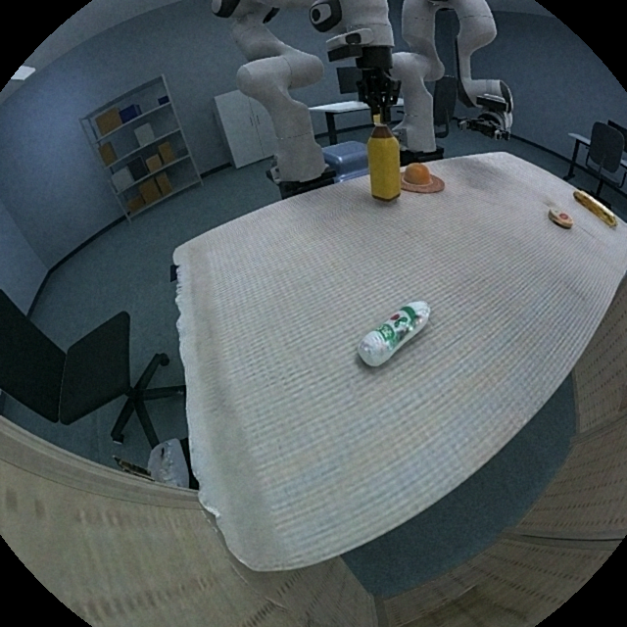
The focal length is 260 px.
Between the drink bottle at pixel x=387, y=165 and the brown woven coaster at pixel x=439, y=187, the one more in the foreground is the drink bottle.
In this image, the depth of the office chair at pixel x=22, y=352 is roughly 59 centimetres.
The estimated depth of the orange jelly cup at pixel x=413, y=174 from the camera is 61 centimetres.
The depth of the yellow gold snack packet at pixel x=580, y=198 is 51 centimetres.
Taking depth into account, the yellow gold snack packet at pixel x=580, y=198 and the drink bottle at pixel x=387, y=165 are 76 centimetres apart.
In this image, the depth of the surface at x=206, y=437 is roughly 30 centimetres.
Comparing how far the surface at x=268, y=447 and the surface at x=111, y=498 are from the camera, the farther is the surface at x=268, y=447.
